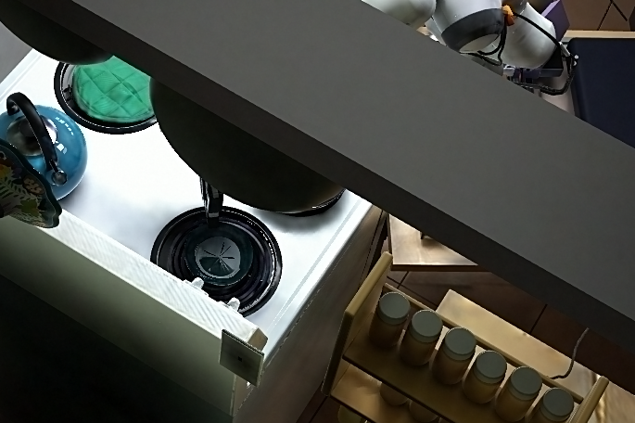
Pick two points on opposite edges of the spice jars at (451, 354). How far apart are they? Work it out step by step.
Real span ≈ 4.3 cm
Endpoints: (438, 347), (469, 363)
Span in the image = √((469 - 438)² + (363 - 347)²) = 35 px
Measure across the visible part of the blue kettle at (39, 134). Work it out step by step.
Real span ≈ 19.8 cm
Endpoints: (6, 100), (82, 178)
Span in the image = √((82 - 6)² + (178 - 100)²) = 109 px
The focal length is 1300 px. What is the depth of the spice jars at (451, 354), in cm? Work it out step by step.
Depth = focal length · real span / span in the image = 1300 · 4.3 / 35 = 159.7 cm
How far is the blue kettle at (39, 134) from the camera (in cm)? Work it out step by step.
Depth = focal length · real span / span in the image = 1300 · 19.8 / 109 = 236.1 cm
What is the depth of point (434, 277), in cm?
351.2
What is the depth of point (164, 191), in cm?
250.6
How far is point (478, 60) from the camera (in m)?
2.560
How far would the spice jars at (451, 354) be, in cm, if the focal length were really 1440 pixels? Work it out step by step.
Depth = focal length · real span / span in the image = 1440 · 4.3 / 35 = 176.9 cm
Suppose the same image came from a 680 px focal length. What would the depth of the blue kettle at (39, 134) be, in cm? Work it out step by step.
Depth = focal length · real span / span in the image = 680 · 19.8 / 109 = 123.5 cm
